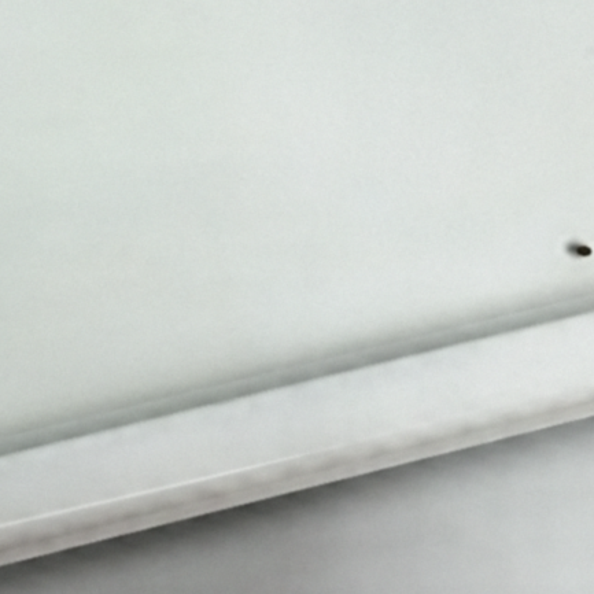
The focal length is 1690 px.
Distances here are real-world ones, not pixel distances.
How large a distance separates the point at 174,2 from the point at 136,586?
0.094 m

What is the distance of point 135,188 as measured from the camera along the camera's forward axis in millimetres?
258

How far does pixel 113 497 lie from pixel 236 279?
0.052 meters

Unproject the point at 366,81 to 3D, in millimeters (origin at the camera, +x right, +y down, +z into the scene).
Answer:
(11, -34, 266)

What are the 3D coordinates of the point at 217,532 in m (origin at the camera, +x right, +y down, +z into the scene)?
(-0.011, 0.034, 0.241)

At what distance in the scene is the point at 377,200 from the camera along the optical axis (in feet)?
0.846

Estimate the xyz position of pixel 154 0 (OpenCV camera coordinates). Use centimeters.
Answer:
(-2.3, -4.7, 27.1)

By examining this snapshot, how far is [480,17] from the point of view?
271 mm

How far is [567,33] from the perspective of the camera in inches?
10.64

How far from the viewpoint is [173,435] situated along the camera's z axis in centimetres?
21.4

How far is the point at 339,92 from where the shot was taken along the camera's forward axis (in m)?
0.265

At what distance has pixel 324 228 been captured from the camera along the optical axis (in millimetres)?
256

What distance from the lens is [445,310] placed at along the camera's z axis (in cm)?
25.1

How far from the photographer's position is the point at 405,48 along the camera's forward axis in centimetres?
26.8
